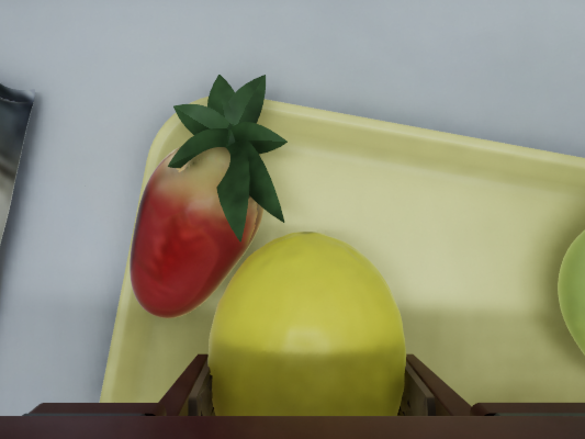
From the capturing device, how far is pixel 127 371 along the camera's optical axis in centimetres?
22.1

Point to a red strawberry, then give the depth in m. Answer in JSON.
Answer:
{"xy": [186, 231], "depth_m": 0.190}

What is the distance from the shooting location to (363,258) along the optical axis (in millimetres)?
172

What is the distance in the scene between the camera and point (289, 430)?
0.313 ft

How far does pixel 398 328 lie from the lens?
6.57 inches

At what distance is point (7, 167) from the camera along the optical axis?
216 millimetres

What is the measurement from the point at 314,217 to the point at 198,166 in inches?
2.29

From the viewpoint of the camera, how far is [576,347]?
232 millimetres

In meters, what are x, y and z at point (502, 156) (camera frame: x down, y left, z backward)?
(-0.024, -0.079, -0.224)

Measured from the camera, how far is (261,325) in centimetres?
15.5

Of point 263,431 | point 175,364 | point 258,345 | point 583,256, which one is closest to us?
point 263,431

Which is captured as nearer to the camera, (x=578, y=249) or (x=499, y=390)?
(x=578, y=249)

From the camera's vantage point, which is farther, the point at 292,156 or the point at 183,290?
the point at 292,156

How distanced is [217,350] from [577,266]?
118 millimetres

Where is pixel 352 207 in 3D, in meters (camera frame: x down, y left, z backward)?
(-0.005, -0.024, -0.232)

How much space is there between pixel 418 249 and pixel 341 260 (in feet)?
0.252

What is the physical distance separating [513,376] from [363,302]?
105 mm

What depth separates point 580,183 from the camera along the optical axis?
0.231 meters
